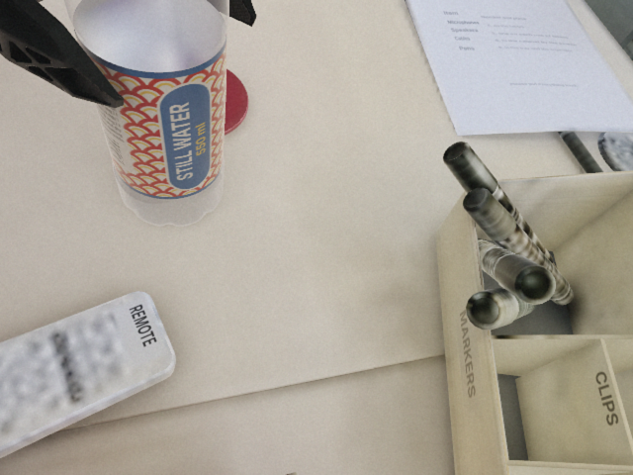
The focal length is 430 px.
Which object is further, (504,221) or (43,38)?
(504,221)

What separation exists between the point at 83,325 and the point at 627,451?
25.8 centimetres

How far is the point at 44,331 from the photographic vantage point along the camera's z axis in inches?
8.41

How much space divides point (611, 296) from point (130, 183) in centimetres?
29.9

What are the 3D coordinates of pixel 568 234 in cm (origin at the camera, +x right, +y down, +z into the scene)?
(18.3, -0.3, 30.9)

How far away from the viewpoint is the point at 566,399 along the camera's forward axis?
0.224 m

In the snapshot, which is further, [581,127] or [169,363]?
[581,127]

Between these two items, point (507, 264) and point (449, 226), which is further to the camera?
point (449, 226)

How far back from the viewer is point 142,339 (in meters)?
0.220

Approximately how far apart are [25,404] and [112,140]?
128mm

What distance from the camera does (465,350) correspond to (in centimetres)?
24.3

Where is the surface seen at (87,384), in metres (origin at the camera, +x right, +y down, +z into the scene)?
(-0.107, 0.069, 0.205)

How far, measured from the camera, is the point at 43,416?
19.5 cm

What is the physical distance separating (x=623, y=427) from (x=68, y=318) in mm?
265

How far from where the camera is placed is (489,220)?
246mm

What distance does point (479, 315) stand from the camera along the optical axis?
0.188 m

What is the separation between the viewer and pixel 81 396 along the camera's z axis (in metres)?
0.202
